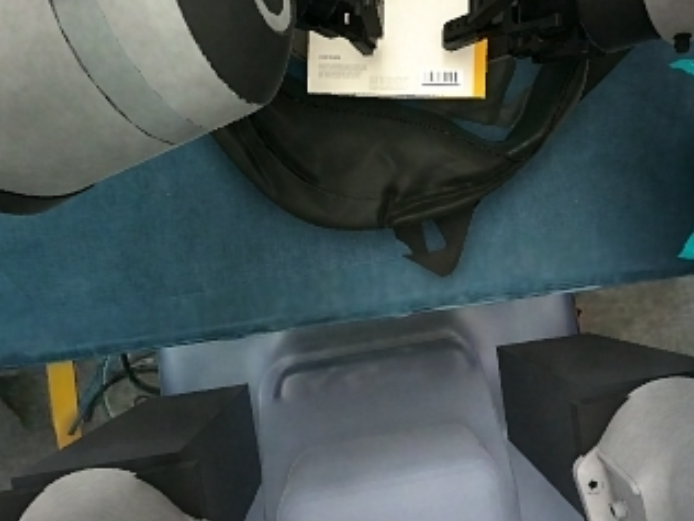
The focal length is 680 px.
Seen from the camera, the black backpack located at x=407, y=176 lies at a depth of 564 millimeters.
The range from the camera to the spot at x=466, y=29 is 530 millimeters.
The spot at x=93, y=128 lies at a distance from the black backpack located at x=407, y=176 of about 304 millimeters.
